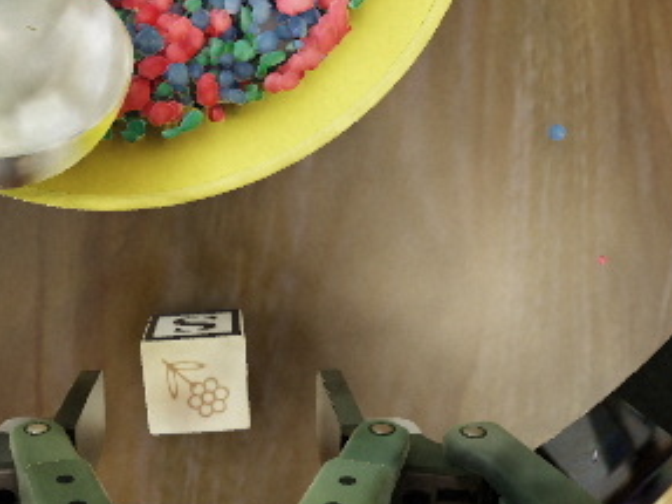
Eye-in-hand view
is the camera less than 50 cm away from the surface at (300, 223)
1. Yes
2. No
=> 1. Yes
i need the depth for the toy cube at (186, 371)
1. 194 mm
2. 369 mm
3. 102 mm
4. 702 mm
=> 1. 194 mm
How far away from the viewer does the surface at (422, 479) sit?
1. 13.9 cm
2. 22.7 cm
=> 1. 13.9 cm
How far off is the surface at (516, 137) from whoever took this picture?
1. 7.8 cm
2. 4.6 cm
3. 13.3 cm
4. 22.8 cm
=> 4. 22.8 cm
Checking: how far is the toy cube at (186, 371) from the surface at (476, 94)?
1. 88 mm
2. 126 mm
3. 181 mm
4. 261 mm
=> 2. 126 mm
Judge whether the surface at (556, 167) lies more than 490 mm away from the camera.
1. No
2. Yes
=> 1. No
